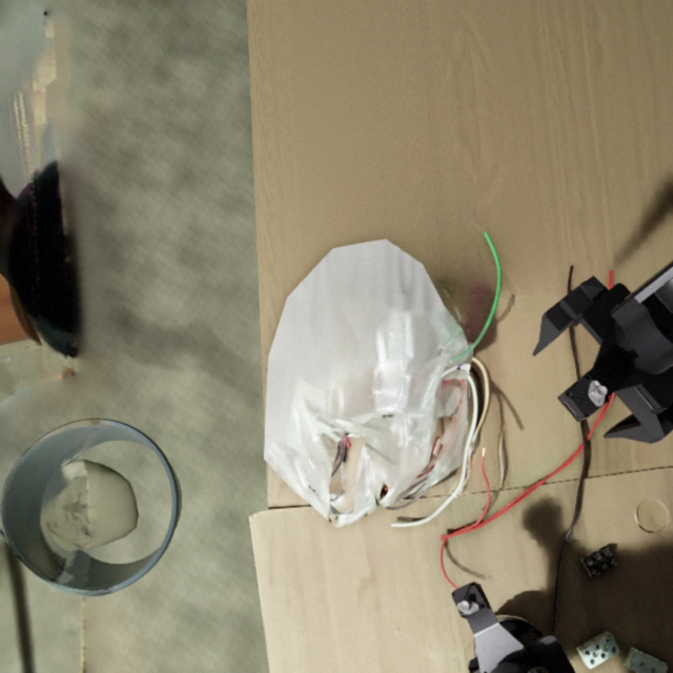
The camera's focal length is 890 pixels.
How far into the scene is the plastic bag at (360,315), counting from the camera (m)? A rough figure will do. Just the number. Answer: 0.96
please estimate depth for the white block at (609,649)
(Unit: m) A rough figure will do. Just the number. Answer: 0.93
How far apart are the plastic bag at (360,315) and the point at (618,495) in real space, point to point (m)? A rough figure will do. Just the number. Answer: 0.34
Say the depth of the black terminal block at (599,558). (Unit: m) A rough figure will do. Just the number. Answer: 0.95
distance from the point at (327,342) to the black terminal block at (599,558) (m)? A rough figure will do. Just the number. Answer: 0.37
